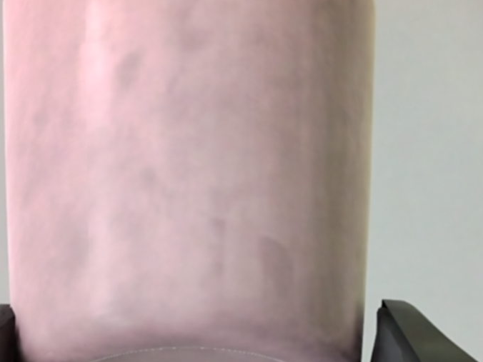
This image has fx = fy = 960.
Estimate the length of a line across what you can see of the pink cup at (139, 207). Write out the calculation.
Physical span ≈ 6.0 cm
Opposite edges: (6, 207), (370, 207)
Span in pixels = 370 − 6 = 364 px
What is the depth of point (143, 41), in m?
0.151
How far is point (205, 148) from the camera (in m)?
0.144
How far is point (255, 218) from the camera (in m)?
0.142
